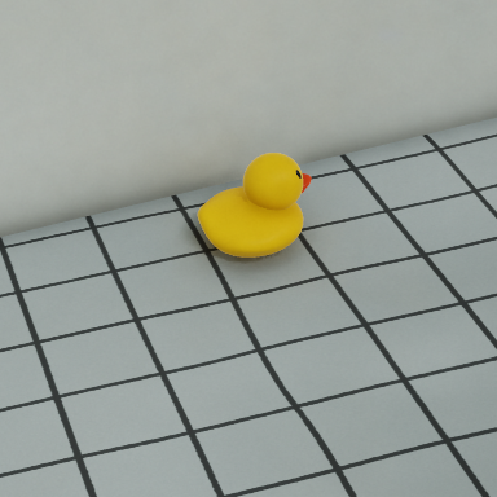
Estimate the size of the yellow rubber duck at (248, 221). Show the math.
Physical size ≈ 5.4 cm
Edges: (218, 249), (304, 173)
Apparent size = sqrt((304 - 218)^2 + (249 - 173)^2) = 115 px
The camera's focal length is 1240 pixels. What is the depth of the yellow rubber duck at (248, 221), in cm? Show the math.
Distance = focal length * physical size / apparent size = 1240 * 5.4 / 115 = 58.2 cm
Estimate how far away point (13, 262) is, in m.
0.609
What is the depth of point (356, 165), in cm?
65.2
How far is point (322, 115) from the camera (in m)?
0.647
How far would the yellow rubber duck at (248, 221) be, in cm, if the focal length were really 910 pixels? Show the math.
Distance = focal length * physical size / apparent size = 910 * 5.4 / 115 = 42.7 cm
